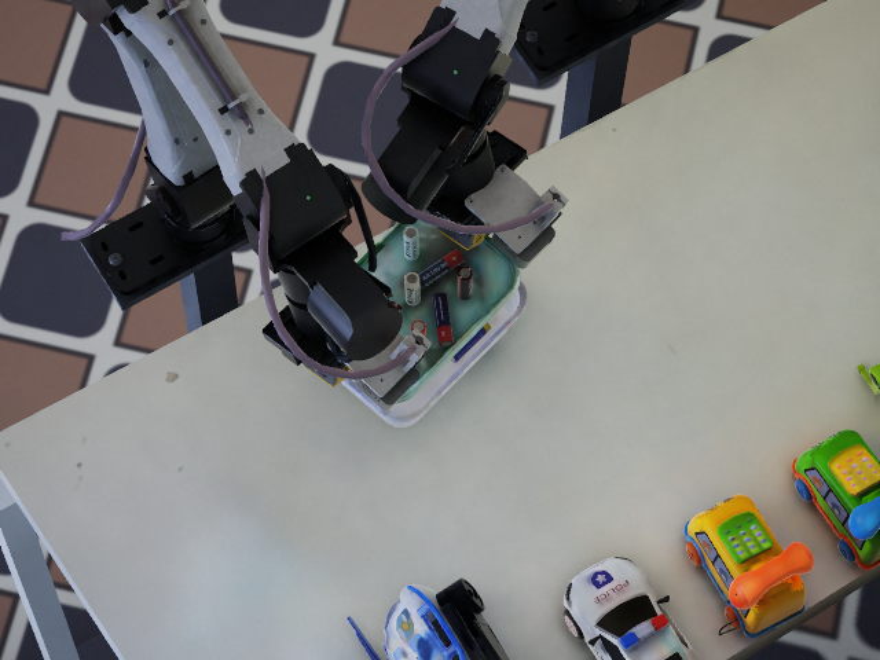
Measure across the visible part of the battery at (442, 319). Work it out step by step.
Physical size ≈ 5.0 cm
Endpoints: (438, 292), (446, 346)
Size in the image = √((446 - 438)² + (346 - 292)²) = 55 px
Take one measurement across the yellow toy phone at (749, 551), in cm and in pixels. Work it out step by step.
Physical size ≈ 12.1 cm
Endpoints: (728, 497), (778, 625)
Size in the image = √((778 - 728)² + (625 - 497)²) = 137 px
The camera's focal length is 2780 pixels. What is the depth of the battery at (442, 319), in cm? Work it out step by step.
Distance from the camera = focal length × physical size / size in the image = 2780 × 5.0 / 55 = 252.7 cm
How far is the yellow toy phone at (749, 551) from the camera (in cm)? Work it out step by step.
Distance from the camera = focal length × physical size / size in the image = 2780 × 12.1 / 137 = 245.5 cm
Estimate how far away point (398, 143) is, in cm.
233.2
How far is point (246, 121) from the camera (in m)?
2.247
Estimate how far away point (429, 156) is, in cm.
232.8
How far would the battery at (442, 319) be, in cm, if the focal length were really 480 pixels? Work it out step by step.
Distance from the camera = focal length × physical size / size in the image = 480 × 5.0 / 55 = 43.6 cm
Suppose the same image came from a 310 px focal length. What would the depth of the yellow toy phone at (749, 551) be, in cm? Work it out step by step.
Distance from the camera = focal length × physical size / size in the image = 310 × 12.1 / 137 = 27.4 cm
